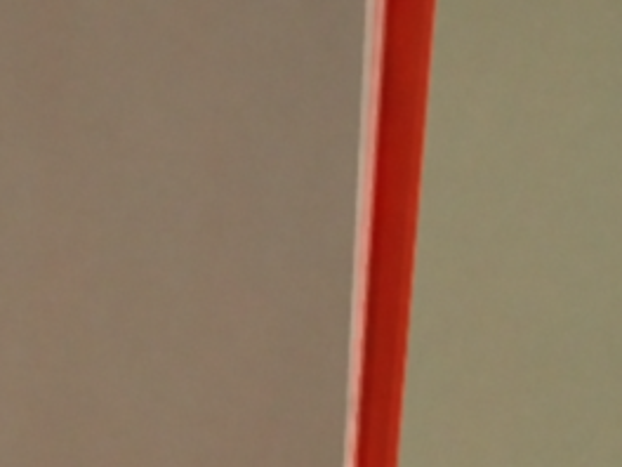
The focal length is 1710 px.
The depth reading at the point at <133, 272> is thirty-seven centimetres.
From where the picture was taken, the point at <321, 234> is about thirty-seven centimetres away.
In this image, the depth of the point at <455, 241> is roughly one hundred twenty-one centimetres.
